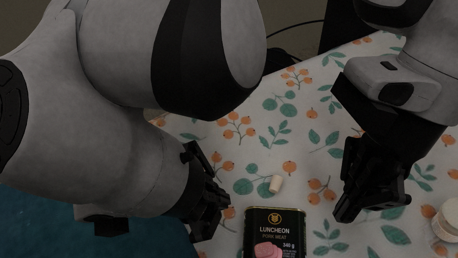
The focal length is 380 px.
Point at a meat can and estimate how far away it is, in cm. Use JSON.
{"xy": [274, 234], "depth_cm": 56.3}
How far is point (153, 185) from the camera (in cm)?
32.2
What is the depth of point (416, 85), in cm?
36.7
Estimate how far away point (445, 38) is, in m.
0.357
